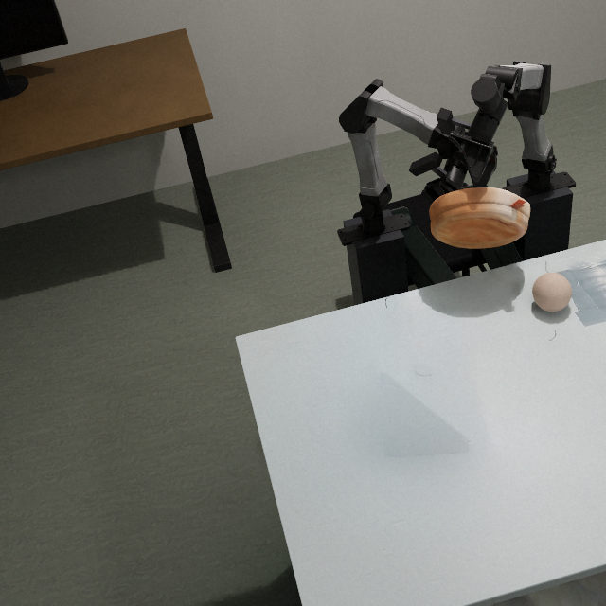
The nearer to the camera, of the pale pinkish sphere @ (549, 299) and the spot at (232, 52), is the pale pinkish sphere @ (549, 299).
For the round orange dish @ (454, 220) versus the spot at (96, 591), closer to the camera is the round orange dish @ (454, 220).
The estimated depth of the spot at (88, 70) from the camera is 3.34 m.
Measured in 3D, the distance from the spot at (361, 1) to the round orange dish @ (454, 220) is 2.04 m.
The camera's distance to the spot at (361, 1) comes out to 3.62 m.
